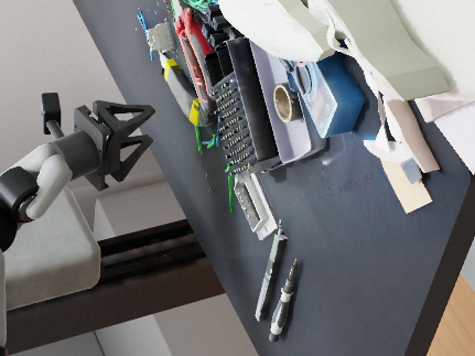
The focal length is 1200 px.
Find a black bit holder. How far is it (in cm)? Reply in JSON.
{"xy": [224, 71], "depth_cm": 142.3}
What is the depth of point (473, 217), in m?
1.118
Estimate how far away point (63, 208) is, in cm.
187.7
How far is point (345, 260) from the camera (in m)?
1.332
